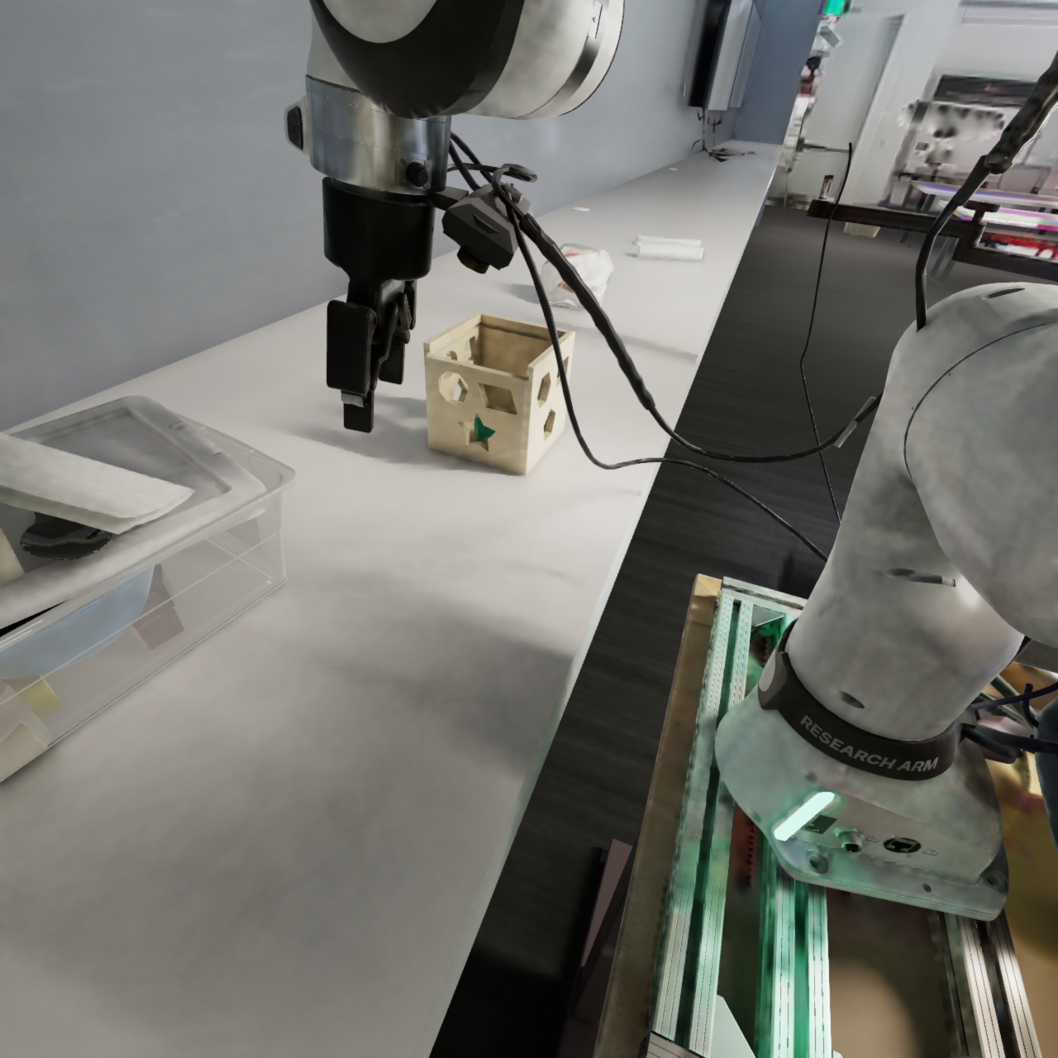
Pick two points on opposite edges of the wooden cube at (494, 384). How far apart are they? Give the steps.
True size ~ 21.2 cm
Opposite edges: (491, 314), (499, 468)
Size in pixels = sqrt((499 - 491)**2 + (468 - 314)**2) = 154 px
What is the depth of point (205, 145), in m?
0.816
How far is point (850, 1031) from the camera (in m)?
0.386
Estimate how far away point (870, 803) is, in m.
0.375
